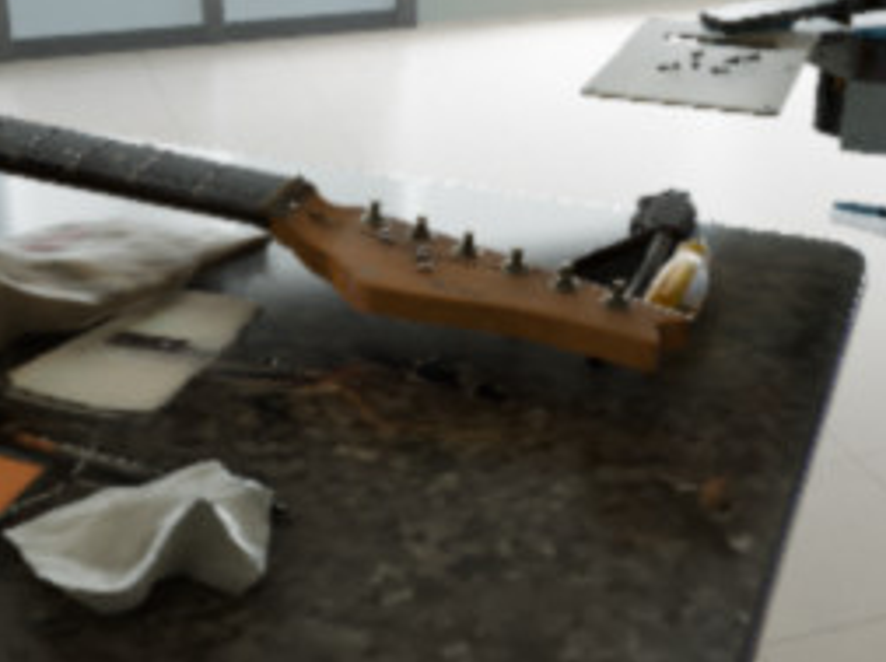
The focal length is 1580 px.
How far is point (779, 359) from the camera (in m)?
0.73
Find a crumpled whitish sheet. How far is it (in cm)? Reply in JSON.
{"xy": [155, 534], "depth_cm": 55.8}
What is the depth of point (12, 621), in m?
0.54
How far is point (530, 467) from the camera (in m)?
0.64
